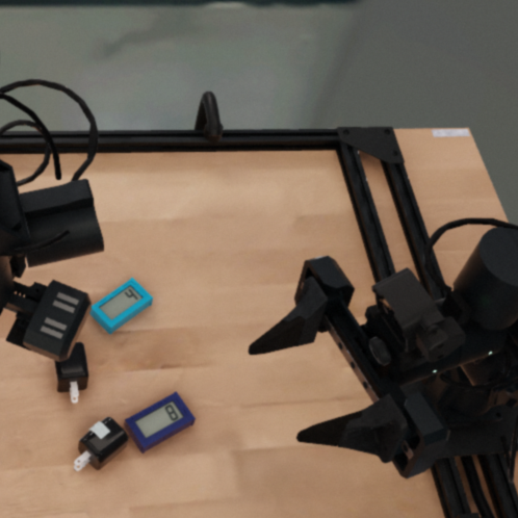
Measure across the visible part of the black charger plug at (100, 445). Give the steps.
Real size: about 5.8 cm
Edges: (75, 471), (119, 426)
Size in the image = sqrt((119 - 75)^2 + (471 - 426)^2) = 63 px
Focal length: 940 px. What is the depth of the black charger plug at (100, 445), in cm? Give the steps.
Depth = focal length * real size / size in the image = 940 * 5.8 / 63 = 86.5 cm
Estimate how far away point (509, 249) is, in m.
0.710
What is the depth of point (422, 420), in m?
0.687
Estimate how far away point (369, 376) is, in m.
0.740
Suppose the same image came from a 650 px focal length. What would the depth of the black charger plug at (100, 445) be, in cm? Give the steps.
Depth = focal length * real size / size in the image = 650 * 5.8 / 63 = 59.8 cm
